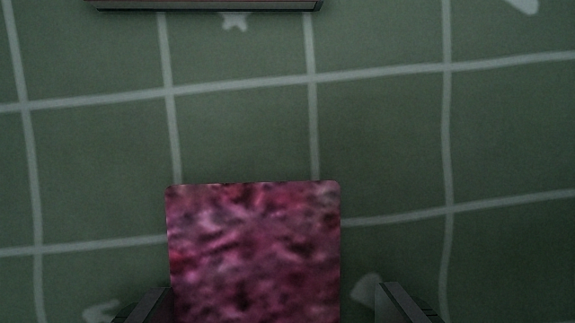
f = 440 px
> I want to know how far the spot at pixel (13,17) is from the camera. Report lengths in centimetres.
14.3
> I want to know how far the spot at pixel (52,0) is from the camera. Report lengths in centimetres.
14.3
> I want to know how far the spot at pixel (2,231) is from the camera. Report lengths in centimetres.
14.8
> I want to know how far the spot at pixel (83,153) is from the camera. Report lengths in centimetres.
14.7
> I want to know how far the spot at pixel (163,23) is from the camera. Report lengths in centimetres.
14.5
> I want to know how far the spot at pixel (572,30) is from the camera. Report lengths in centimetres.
15.2
